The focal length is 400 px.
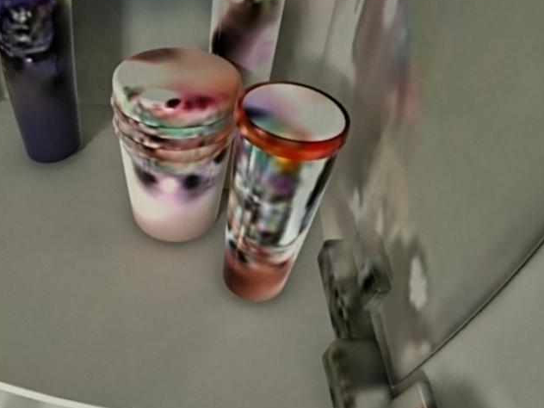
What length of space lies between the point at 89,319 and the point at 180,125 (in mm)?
113

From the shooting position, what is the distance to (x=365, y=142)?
19.6cm

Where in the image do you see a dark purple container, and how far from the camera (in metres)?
(23, 15), 0.174 metres

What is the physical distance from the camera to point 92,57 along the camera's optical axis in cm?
28.8

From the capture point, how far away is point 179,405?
0.167 m

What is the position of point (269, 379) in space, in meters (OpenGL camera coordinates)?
(0.000, -0.088, -0.186)

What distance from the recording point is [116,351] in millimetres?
179

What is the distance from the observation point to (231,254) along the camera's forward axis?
0.637ft

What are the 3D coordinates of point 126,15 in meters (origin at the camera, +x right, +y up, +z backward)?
(-0.111, 0.144, -0.265)

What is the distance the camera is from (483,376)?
0.283 feet

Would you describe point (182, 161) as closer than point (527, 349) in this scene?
No

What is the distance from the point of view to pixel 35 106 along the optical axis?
0.220 metres

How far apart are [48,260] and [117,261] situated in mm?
42

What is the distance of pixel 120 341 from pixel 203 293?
0.053 metres

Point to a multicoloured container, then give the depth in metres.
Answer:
(295, 145), 0.134 metres

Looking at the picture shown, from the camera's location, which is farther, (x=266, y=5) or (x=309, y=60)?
(x=309, y=60)

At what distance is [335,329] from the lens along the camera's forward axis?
0.515 ft

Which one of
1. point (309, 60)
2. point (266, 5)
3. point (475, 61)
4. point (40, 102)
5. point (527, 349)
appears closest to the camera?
point (527, 349)

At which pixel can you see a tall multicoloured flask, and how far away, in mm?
(248, 19), 184 mm

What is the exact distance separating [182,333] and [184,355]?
13mm
